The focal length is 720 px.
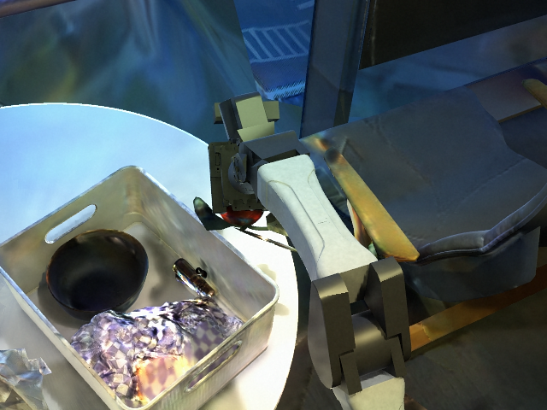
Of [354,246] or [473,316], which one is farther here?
[473,316]

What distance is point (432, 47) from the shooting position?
2.25 meters

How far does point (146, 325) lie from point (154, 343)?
45 mm

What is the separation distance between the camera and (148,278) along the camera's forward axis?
129.3 centimetres

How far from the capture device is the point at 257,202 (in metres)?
1.02

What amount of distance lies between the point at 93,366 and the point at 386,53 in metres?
1.42

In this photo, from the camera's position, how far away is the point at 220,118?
3.228ft

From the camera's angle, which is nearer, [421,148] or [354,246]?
[354,246]

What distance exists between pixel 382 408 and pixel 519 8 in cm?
192.5

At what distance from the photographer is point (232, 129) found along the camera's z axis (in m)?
0.92

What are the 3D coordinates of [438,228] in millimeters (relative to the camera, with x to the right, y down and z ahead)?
(416, 59, 1801)

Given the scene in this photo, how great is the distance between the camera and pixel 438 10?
7.008 ft

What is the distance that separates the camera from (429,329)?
6.306ft

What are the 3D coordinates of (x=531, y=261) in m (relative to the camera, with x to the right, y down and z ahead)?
(0.483, 0.107, 1.343)

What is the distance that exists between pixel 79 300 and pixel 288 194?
61.2cm

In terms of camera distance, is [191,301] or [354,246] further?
[191,301]

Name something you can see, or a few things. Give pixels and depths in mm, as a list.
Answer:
- small shiny brown cylinder (197,281): 1261 mm
- black bowl (116,273): 1290 mm

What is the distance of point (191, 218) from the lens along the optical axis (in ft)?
3.93
